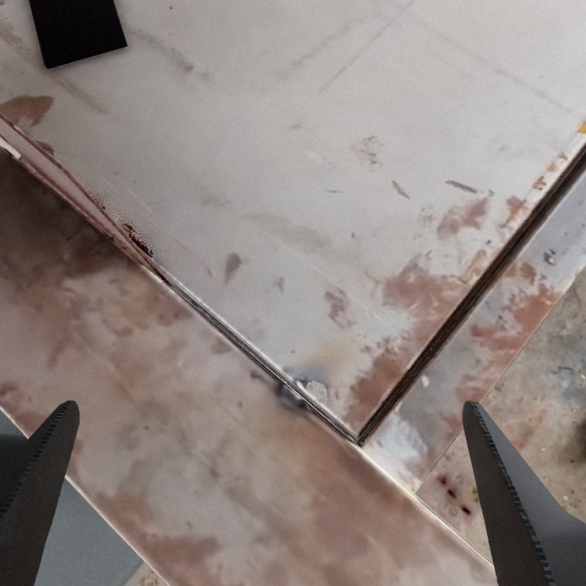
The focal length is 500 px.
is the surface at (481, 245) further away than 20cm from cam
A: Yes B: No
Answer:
A
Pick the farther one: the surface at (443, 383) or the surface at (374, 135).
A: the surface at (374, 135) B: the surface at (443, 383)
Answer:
A
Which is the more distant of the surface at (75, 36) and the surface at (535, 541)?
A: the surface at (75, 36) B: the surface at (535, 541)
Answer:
A
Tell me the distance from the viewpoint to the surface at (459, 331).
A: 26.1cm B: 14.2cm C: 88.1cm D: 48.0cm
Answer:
A
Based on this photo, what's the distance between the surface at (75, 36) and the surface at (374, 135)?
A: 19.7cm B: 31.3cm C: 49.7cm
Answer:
A
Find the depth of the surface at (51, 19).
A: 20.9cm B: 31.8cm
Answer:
B
